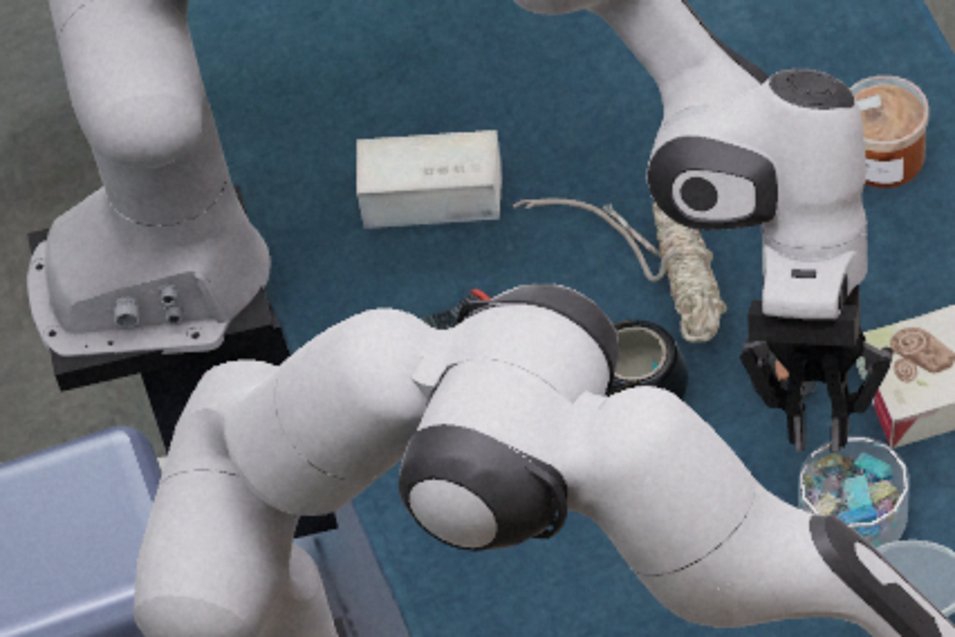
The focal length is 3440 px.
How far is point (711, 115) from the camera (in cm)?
283.4
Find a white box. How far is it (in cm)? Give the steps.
Position in the image: (467, 176)
Endpoints: (356, 184), (501, 174)
Size in the image = √((501 - 356)² + (184 - 174)²) = 145 px
True size ≈ 13.6 cm
Depth = focal length × true size / size in the image = 3440 × 13.6 / 145 = 322.6 cm
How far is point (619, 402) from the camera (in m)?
2.432
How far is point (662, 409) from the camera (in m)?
2.422
